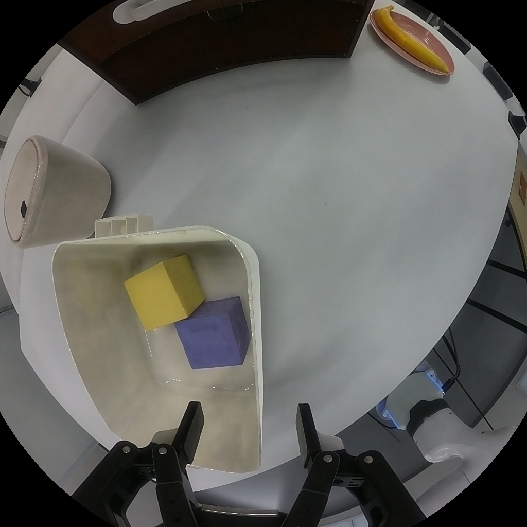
Operator: Can you see if the purple cube is left of the fingertips?
Robot: yes
Operator: How far forward, along the gripper's axis, is the purple cube from the tips of the jaws? No need to be exact. Reply in plain English.
Robot: Moving straight along its axis, the tool tip reaches the level of the purple cube after 3 in.
Operator: Which direction and how far sideways to align the fingertips with the white trash bin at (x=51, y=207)? No need to be exact. Reply in plain English.
Robot: The lateral shift required before the jaws line up with the white trash bin is 9 in left.
Operator: Figure out if the end effector must move up or down in its own image frame to point at the white trash bin. Reply in plain English.
Robot: Aiming the end effector at the white trash bin requires, in the camera image, a move up.
Operator: Compute the x-y correction (gripper frame, no approach) needed to point the gripper at the yellow block. No need to be exact. Reply in plain English.
Robot: The planar move that aligns the end effector with the yellow block is 4 in left and 2 in up.
Operator: Report the depth value at the white trash bin. No need to be exact. Reply in plain English.
Robot: Relative to the camera, the white trash bin sits at a depth of 5 in.
